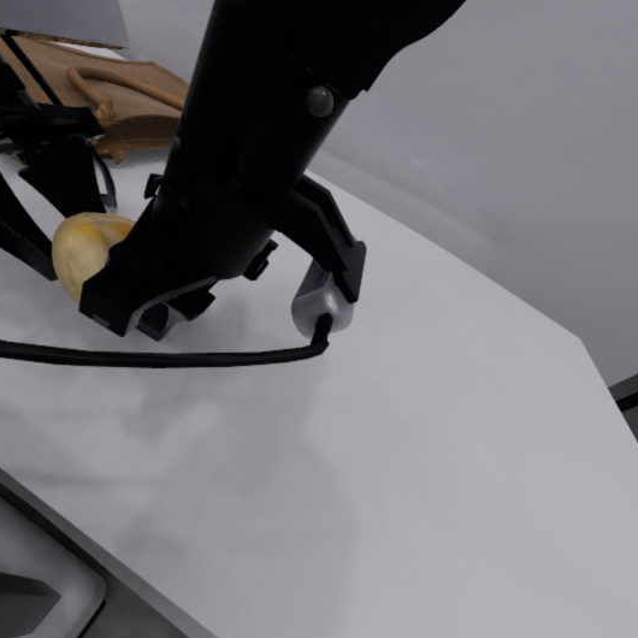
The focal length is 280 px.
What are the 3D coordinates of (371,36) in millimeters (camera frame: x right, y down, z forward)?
(15, -88, 80)

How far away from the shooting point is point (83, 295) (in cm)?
10.4

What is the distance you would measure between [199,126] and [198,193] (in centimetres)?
2.4

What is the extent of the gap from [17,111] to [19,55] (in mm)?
48

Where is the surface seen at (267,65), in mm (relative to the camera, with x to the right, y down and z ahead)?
(-17, -81, 82)

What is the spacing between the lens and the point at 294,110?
3.58 inches

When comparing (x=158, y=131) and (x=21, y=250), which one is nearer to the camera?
(x=21, y=250)

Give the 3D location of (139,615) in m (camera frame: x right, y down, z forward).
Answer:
(-0.382, 0.606, 0.631)

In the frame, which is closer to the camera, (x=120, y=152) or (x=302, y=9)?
(x=302, y=9)

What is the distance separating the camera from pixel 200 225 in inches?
4.54

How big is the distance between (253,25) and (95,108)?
387 mm

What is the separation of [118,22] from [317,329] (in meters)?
0.194

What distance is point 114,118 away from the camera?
0.309m

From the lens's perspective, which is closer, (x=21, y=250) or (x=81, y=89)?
(x=21, y=250)

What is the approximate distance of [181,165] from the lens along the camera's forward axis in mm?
110

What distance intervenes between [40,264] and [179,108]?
15.36 inches

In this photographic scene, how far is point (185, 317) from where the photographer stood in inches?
5.82

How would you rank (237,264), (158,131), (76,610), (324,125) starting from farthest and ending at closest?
(76,610)
(158,131)
(237,264)
(324,125)

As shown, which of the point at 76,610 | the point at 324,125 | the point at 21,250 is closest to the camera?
the point at 324,125

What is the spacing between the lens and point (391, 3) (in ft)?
0.240

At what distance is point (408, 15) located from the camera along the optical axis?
78mm

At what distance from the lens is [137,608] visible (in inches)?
25.02

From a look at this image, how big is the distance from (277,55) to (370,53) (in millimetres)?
30
